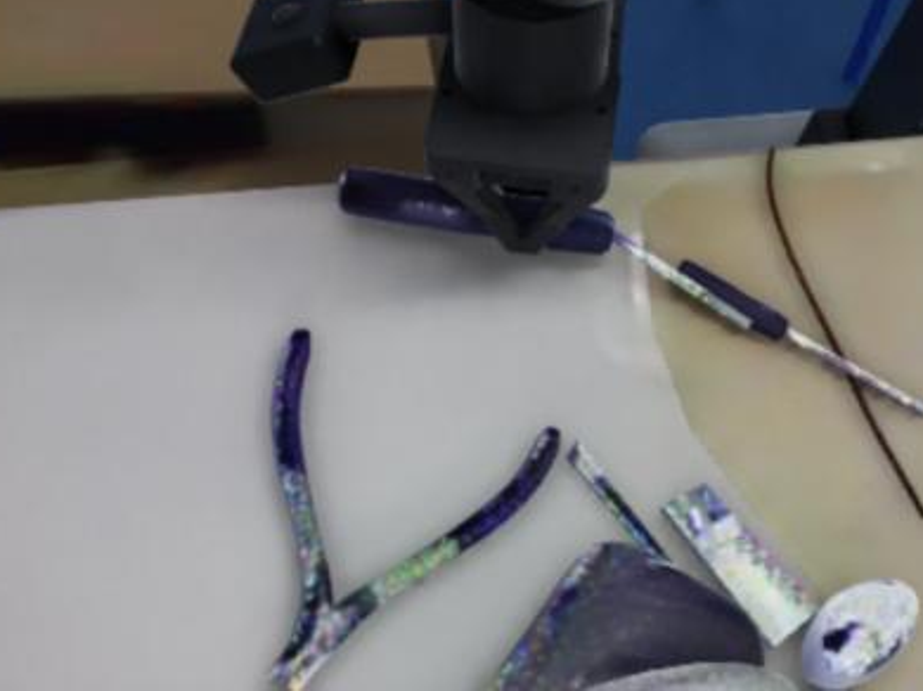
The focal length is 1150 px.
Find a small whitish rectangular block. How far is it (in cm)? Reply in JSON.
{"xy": [786, 614], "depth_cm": 46.0}
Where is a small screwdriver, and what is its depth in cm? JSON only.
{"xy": [741, 301], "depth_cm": 51.4}
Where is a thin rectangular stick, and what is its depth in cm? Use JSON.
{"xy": [637, 533], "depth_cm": 47.1}
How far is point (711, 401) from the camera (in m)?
0.505
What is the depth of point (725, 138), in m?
1.259
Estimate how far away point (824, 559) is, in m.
0.481
